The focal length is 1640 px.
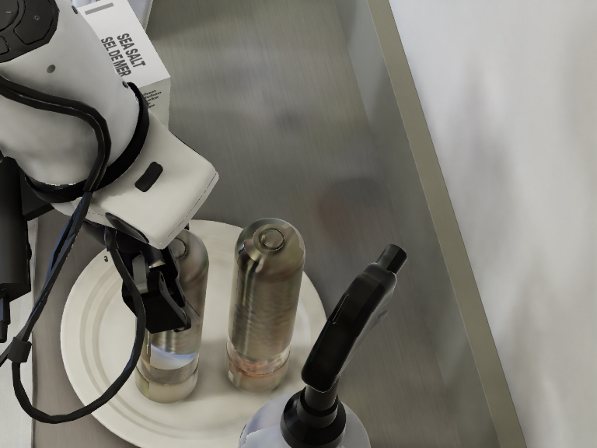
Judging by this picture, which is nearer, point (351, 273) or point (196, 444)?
point (196, 444)

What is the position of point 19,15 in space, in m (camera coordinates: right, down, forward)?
(-0.162, -0.121, 0.952)

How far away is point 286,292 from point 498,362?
0.638 ft

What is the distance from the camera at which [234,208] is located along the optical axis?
149.6cm

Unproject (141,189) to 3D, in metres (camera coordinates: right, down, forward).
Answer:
(-0.100, -0.022, 1.048)

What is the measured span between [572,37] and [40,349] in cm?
56.3

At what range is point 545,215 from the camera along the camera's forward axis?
1177mm

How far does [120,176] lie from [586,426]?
373 millimetres

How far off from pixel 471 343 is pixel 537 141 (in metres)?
0.224

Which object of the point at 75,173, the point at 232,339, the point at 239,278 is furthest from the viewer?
the point at 232,339

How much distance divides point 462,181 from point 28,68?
0.509m

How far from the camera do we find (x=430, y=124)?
143.4cm

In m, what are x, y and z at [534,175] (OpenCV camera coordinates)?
(0.171, -0.035, 1.189)

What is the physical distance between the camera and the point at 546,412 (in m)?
1.232

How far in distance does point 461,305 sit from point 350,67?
1.112ft

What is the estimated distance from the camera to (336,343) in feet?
3.610

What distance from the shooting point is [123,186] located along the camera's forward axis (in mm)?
1050

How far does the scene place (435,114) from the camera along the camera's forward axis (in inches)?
55.65

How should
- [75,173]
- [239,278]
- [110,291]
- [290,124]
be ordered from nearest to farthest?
[75,173] < [239,278] < [110,291] < [290,124]

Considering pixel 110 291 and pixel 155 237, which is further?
pixel 110 291

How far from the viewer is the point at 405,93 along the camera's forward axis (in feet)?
4.783

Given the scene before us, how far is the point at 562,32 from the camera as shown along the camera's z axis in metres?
1.098
